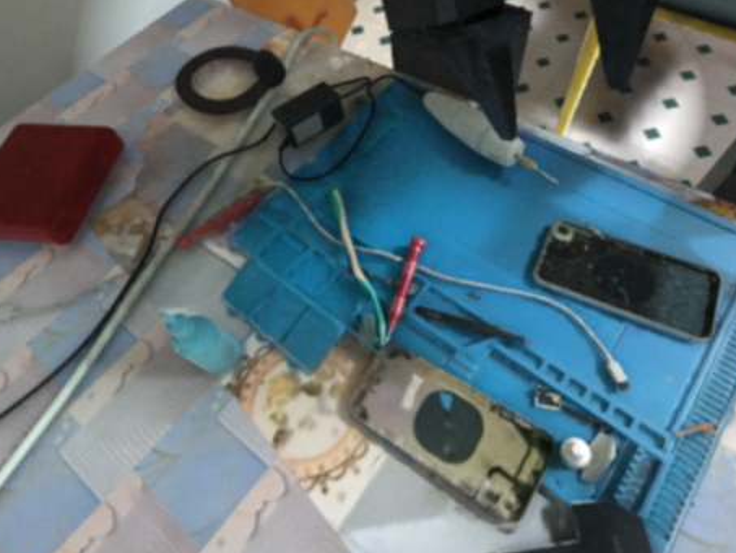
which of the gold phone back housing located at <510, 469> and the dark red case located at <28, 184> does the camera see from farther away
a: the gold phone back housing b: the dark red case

b

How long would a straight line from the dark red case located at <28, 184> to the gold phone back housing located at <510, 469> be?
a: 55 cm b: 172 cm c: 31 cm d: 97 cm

a

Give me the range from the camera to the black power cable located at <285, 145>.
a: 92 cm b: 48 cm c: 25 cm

b

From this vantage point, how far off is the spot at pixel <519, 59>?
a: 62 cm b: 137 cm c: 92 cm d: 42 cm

a

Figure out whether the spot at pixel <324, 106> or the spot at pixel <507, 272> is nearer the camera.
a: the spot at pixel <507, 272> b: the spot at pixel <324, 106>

a

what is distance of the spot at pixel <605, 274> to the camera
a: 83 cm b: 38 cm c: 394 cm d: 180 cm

b

